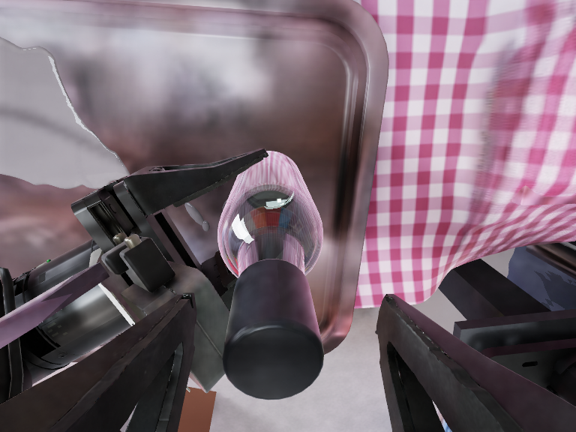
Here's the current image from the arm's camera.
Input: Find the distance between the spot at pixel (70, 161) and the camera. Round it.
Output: about 23 cm
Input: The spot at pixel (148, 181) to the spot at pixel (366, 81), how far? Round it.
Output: about 16 cm
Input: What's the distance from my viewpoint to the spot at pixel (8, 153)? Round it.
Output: about 22 cm
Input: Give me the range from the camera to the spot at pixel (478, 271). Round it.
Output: about 45 cm
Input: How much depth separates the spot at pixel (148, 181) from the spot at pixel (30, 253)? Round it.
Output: about 10 cm
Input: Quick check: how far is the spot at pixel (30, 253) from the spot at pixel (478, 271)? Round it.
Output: about 53 cm
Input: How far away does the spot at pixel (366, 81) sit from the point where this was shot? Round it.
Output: about 22 cm
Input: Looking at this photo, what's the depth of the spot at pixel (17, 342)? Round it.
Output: about 13 cm
